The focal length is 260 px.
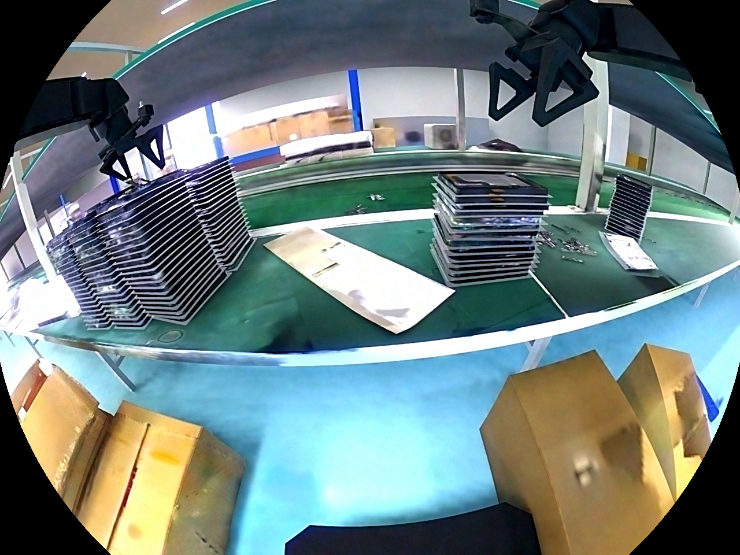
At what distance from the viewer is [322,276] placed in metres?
0.357

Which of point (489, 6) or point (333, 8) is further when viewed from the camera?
point (333, 8)

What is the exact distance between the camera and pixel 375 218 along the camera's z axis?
51.9cm

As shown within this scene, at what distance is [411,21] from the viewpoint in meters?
0.462

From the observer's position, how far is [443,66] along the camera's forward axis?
100.2cm

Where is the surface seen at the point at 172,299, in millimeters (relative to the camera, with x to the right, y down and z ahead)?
(-258, 28, 273)

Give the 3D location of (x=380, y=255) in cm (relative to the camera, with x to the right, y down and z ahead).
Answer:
(1.5, -3.3, 39.2)

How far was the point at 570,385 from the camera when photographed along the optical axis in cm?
51.9

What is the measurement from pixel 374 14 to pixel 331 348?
74.3cm

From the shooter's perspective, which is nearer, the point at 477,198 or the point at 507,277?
the point at 477,198

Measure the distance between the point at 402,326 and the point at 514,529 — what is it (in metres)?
0.635

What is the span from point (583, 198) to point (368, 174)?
697 millimetres

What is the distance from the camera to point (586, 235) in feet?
1.312

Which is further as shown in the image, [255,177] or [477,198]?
[255,177]

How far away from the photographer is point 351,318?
0.282 meters

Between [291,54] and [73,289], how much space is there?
3.037 feet

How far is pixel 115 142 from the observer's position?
23.8 cm
